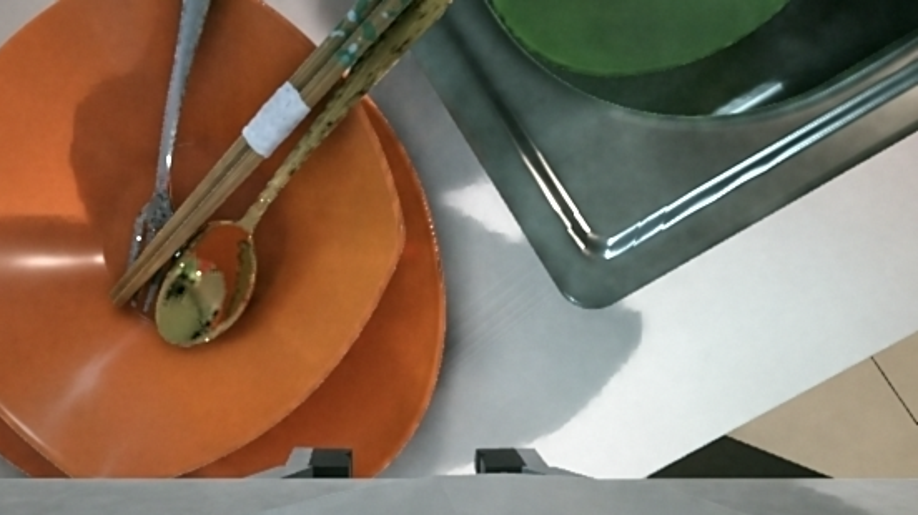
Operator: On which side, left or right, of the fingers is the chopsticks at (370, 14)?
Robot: left
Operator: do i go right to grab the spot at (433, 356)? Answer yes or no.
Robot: yes
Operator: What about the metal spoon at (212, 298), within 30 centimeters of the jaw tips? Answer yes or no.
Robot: yes
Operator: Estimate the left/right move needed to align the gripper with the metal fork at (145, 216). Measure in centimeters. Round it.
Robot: left by 11 centimeters
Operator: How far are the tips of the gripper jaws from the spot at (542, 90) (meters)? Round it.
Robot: about 0.21 meters
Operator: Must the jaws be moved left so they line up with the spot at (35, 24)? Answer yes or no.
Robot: yes
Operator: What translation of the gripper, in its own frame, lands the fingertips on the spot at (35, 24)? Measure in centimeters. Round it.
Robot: left by 15 centimeters, then up by 15 centimeters, then forward by 11 centimeters
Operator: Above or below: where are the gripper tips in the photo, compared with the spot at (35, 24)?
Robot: below
